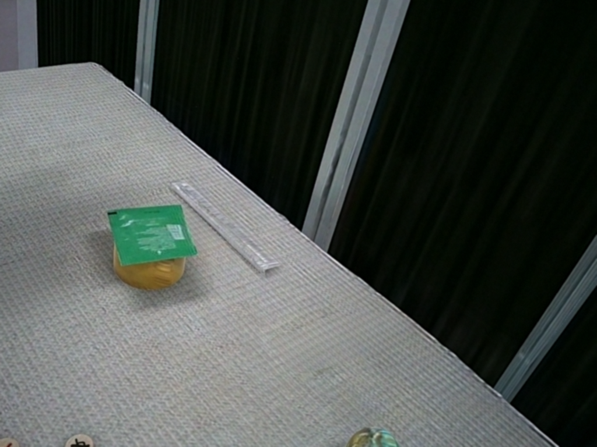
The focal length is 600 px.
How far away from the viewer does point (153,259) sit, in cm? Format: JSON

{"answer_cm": 69.0}

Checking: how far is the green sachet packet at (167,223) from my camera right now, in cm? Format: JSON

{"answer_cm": 74.1}

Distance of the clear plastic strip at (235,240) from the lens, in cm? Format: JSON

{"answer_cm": 81.8}

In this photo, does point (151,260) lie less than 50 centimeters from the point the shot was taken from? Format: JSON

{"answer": false}

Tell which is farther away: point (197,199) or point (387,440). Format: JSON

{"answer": "point (197,199)"}

